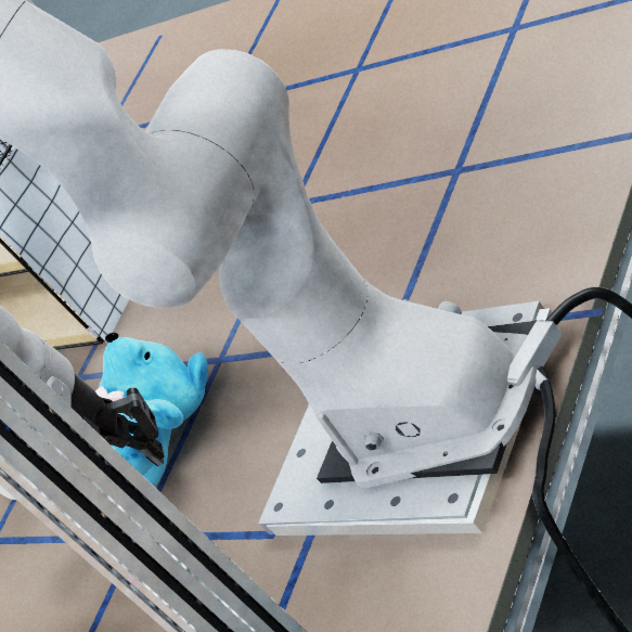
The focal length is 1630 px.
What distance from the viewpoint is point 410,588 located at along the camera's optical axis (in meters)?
1.447

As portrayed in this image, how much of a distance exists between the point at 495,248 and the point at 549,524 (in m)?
0.369

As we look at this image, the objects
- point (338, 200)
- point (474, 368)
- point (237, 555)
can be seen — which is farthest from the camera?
point (338, 200)

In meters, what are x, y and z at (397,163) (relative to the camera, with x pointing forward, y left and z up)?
(1.914, -0.095, 0.179)

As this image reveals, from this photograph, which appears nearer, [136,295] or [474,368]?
[136,295]

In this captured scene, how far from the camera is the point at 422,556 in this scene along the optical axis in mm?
1464

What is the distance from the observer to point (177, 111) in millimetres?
1371

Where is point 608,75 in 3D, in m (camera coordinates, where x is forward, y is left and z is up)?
(1.787, -0.319, 0.263)

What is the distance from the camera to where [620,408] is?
2546mm

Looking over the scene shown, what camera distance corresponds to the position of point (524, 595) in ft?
4.640

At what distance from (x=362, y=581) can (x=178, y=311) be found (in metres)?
0.587

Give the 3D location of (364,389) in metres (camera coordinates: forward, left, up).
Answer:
(1.472, -0.044, -0.067)

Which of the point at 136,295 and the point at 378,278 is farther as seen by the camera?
the point at 378,278

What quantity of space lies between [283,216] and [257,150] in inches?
2.71

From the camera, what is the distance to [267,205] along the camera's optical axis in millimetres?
1414

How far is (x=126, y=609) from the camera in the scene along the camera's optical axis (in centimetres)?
165.5

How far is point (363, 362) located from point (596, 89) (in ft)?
1.648

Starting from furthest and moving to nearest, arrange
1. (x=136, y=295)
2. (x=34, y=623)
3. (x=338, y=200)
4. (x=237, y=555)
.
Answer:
(x=338, y=200) → (x=34, y=623) → (x=237, y=555) → (x=136, y=295)

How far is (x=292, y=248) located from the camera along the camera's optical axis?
1.418 metres

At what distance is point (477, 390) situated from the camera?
1.463 m

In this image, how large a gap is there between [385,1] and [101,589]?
918 mm

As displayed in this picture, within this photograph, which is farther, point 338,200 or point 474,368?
point 338,200

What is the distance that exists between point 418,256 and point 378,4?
1.824ft
